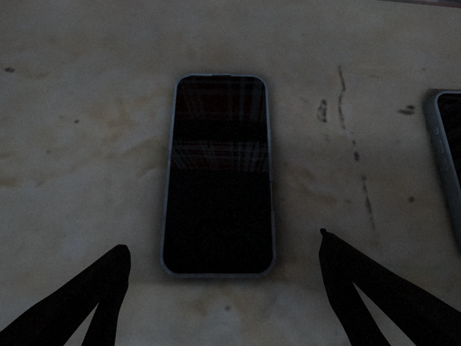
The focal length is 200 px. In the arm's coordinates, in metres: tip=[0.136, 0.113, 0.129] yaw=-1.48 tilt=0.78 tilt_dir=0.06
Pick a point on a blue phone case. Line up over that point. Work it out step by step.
Blue phone case: pixel (452, 182)
Spot straight below the gripper: (224, 246)
Offset right in the picture ~ 0.173 m
Offset up in the picture ~ 0.039 m
Picture right, in the arm's axes = (cos(yaw), sin(yaw)) = (cos(-1.48), sin(-1.48)) = (0.091, -0.996)
Picture up, in the arm's axes = (-sin(yaw), cos(yaw)) = (0.996, 0.091)
Move = offset right * picture right + offset up * picture up = 0.173 * (0.091, -0.996) + 0.039 * (0.996, 0.091) = (0.055, -0.169) m
Goal = tip + move = (0.136, 0.113) + (0.055, -0.169) = (0.191, -0.056) m
Distance to move = sqrt(0.055**2 + (-0.169)**2) = 0.178 m
Lined up already (within 0.02 m)? 0.178 >= 0.02, so no
